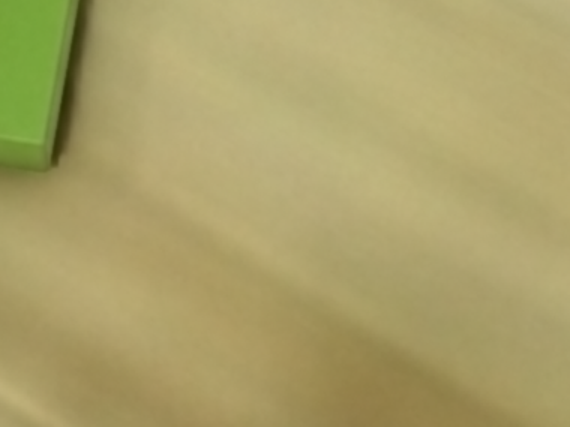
Where along the depth axis is the green block at pixel [6, 114], counting from the camera? A rough figure will do. Say it as you would aloud.
Answer: Fifteen centimetres
Is the spot at pixel [93, 300] nearer to the camera than the spot at pixel [446, 17], or the other way round?
Answer: The spot at pixel [93, 300]
How far is the spot at pixel [267, 361] from where the picture was taken? A rough figure will do. Say it as you would aloud.
Answer: Sixteen centimetres
In this picture, how far from the camera is the spot at pixel [290, 111]? A rough figure will do. Say it as you would aloud.
Answer: Eighteen centimetres
In the actual world, the green block at pixel [6, 114] is how far from the spot at pixel [470, 301]? A rough figure will do. Say it as you would aloud.
Answer: Eight centimetres
How far would I have to move to get from the spot at pixel [446, 17] to the spot at pixel [257, 90] in a straight line? A rough figure will do. Say it as you would aloud.
Answer: Four centimetres
Let me know whether the spot at pixel [257, 90] is farther from the camera than 9.1 centimetres. Reply YES or NO.
Answer: YES
Tell me if the spot at pixel [470, 301] is nearer to the camera than 30 centimetres. Reply YES or NO.
Answer: YES
